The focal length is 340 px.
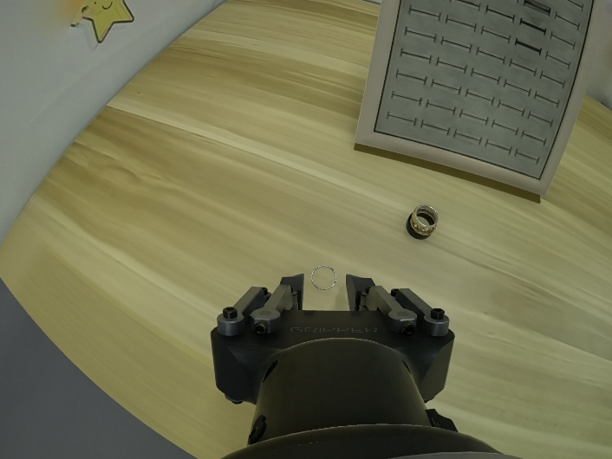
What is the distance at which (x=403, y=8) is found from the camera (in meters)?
0.221

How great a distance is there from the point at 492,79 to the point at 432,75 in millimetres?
52

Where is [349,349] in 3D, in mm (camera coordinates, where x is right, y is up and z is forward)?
(11, -32, 84)

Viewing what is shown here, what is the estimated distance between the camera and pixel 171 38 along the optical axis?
390 mm

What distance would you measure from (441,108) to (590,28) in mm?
165

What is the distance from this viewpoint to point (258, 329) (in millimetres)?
117

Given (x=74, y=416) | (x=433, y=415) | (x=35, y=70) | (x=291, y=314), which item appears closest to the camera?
(x=433, y=415)

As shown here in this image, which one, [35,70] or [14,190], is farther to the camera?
[14,190]

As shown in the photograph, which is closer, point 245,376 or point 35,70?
point 245,376

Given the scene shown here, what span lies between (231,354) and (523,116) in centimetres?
28.8

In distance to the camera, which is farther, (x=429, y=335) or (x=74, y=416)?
(x=74, y=416)

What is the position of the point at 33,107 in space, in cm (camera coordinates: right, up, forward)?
(-27.8, 12.3, 24.9)

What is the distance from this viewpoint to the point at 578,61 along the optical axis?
0.197m

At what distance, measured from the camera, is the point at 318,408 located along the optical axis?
61 mm

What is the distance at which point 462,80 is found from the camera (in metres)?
0.240

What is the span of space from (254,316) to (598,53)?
1.843ft

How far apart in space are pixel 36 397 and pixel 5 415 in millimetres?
207

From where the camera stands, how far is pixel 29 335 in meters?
0.896

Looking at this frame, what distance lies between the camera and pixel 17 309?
934 mm

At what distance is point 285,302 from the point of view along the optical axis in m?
0.147

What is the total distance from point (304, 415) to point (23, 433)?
1381mm

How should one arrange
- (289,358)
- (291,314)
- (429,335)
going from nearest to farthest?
(289,358)
(429,335)
(291,314)

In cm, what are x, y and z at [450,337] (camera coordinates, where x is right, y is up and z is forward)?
(5.4, -4.0, 11.3)
